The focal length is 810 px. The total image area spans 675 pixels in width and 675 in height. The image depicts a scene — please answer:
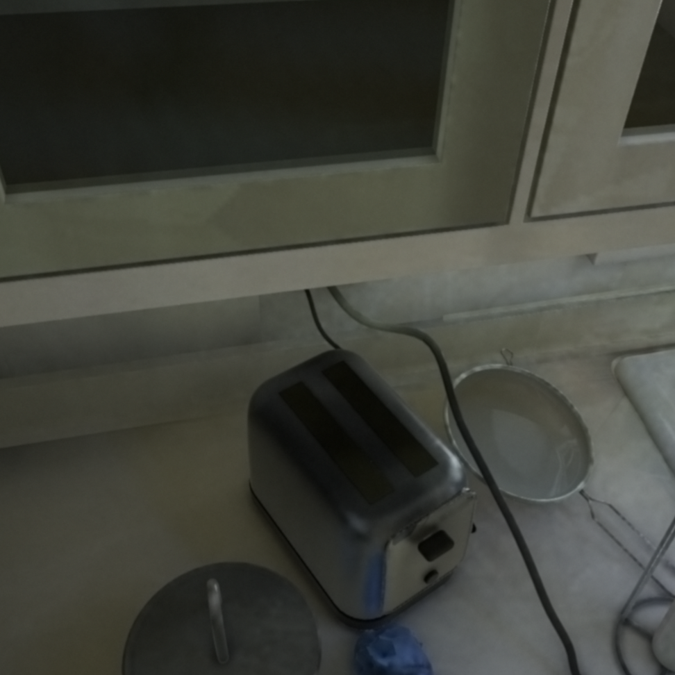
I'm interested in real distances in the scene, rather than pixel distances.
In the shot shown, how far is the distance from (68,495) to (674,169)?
0.759 m

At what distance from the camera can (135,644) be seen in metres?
0.730

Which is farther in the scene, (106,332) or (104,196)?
(106,332)

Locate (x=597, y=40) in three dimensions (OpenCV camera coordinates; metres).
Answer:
(0.147, -0.168, 0.454)

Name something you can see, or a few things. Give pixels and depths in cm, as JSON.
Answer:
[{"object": "wire paper towel holder", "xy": [624, 611], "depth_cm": 86.4}, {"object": "toaster", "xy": [392, 474], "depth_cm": 78.1}, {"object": "crumpled blue rag", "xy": [396, 653], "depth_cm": 76.6}, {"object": "round kitchen utensil", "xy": [560, 455], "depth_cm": 102.0}, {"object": "grey cord", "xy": [532, 567], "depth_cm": 80.1}]

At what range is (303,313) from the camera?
101.9 cm

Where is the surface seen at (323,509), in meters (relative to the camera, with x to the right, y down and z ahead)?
(-0.013, 0.164, 0.775)

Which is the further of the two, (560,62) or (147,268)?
(147,268)

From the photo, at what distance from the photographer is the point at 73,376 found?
997mm

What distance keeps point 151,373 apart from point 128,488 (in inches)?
5.57

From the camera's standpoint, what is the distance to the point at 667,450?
1019mm

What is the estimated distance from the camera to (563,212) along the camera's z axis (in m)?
0.541

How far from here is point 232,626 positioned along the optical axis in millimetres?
717

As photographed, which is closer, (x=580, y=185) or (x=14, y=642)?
(x=580, y=185)

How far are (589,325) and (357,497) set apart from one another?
52.7 cm

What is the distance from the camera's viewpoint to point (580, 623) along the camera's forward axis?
0.865m

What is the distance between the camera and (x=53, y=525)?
0.945 meters

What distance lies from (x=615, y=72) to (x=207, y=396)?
0.717 m
